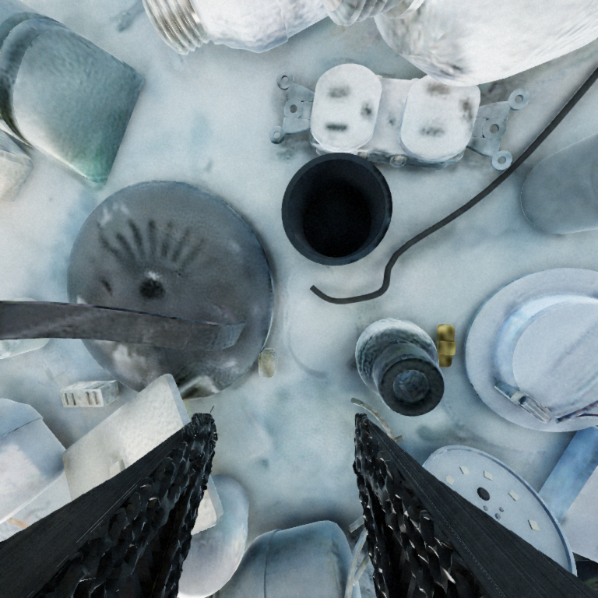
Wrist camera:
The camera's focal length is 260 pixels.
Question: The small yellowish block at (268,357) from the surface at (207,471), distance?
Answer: The direct distance between the small yellowish block at (268,357) and the surface at (207,471) works out to 2.4 inches.

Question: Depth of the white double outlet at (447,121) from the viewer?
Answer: The white double outlet at (447,121) sits 4.1 inches from the camera.

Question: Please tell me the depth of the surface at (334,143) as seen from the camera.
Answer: Looking through the camera, the surface at (334,143) is about 4.4 inches away.

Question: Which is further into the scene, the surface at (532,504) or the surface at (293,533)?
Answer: Of the surface at (532,504) and the surface at (293,533), the more remote from the camera is the surface at (293,533).

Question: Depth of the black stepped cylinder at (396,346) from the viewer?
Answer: From the viewpoint of this photo, the black stepped cylinder at (396,346) is 4.3 inches away.

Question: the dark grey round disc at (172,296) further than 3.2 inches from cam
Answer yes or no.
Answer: Yes

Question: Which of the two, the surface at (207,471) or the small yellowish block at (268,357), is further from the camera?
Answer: Measured from the camera, the farther of the surface at (207,471) and the small yellowish block at (268,357) is the small yellowish block at (268,357).

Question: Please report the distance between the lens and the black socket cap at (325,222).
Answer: The camera sees the black socket cap at (325,222) at a depth of 4.9 inches.

